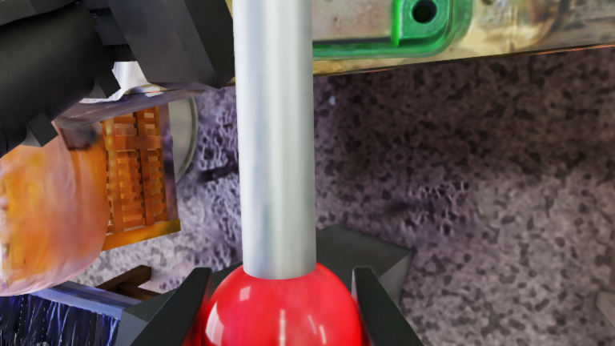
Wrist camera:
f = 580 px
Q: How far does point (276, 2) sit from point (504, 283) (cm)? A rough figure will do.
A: approximately 87 centimetres
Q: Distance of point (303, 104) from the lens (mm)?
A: approximately 114 millimetres
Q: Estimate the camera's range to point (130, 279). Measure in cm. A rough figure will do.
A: approximately 110 centimetres
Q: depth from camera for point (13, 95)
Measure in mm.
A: approximately 243 millimetres
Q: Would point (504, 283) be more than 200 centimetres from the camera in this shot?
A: no
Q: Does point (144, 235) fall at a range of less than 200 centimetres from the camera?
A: yes
